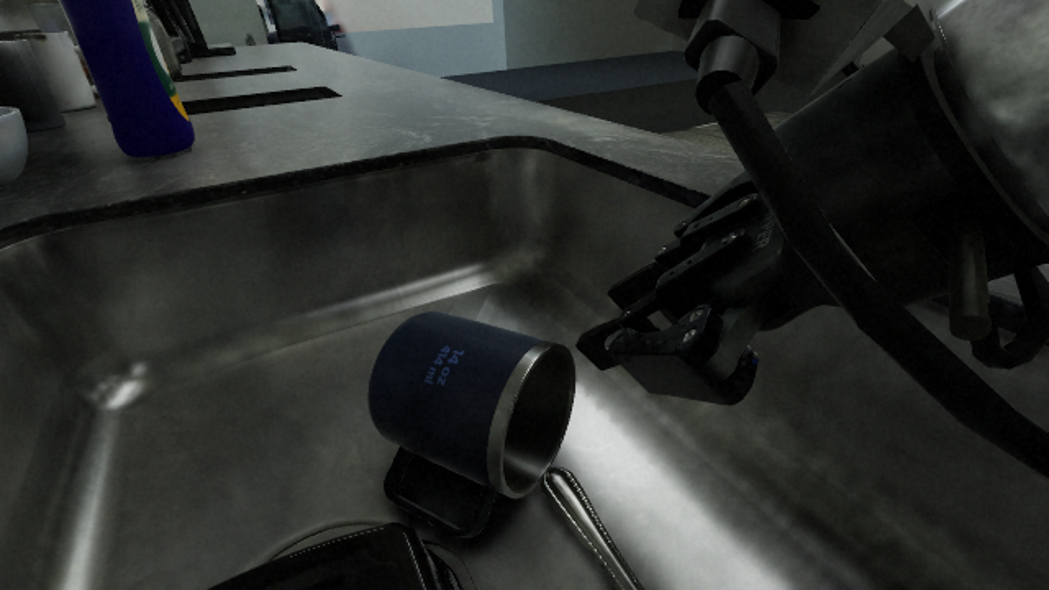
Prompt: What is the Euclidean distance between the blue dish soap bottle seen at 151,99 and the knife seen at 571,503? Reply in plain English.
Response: The distance of the blue dish soap bottle seen at 151,99 from the knife seen at 571,503 is about 46.4 cm.

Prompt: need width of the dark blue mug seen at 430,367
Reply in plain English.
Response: In reality, the dark blue mug seen at 430,367 is 12.2 cm wide.

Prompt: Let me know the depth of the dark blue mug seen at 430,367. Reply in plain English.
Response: Seen from the camera, the dark blue mug seen at 430,367 lies at a depth of 27.9 cm.

